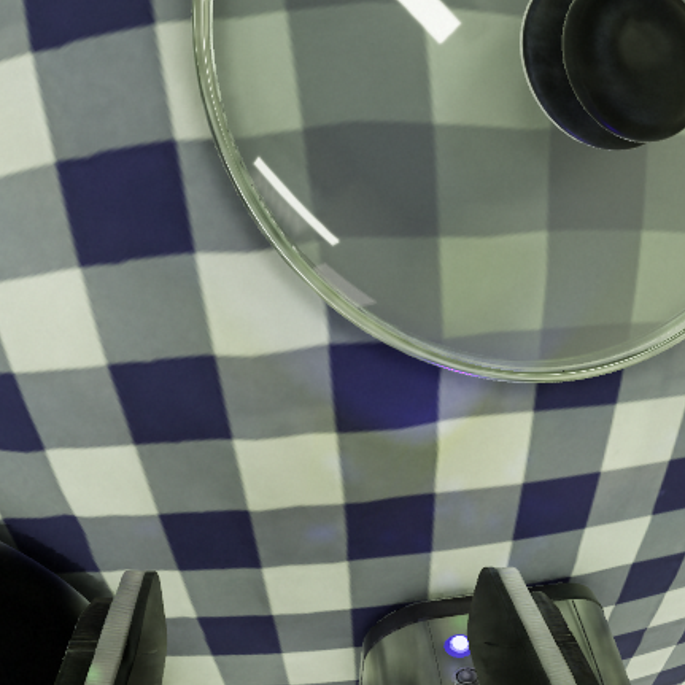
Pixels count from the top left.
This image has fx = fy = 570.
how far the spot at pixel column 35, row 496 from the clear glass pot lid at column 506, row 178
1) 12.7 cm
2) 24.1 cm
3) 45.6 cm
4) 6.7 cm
2

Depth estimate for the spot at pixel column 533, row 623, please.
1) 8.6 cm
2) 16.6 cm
1

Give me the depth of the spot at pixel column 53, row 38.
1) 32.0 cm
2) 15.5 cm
2

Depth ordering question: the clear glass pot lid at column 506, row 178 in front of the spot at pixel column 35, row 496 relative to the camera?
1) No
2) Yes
2

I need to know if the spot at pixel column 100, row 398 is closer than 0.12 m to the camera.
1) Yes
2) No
2

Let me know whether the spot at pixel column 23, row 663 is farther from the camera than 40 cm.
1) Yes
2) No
2

